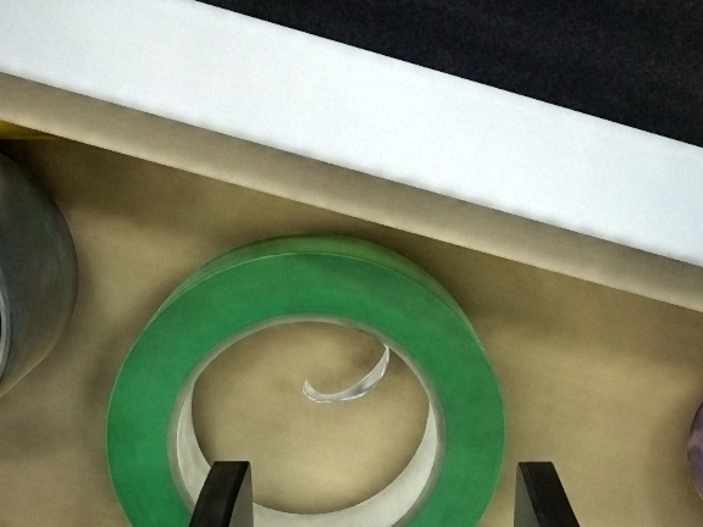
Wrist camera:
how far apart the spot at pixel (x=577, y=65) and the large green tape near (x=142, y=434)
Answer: Roughly 82.5 cm
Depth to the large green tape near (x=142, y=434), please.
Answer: Roughly 22.8 cm
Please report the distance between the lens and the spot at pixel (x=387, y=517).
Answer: Roughly 24.1 cm
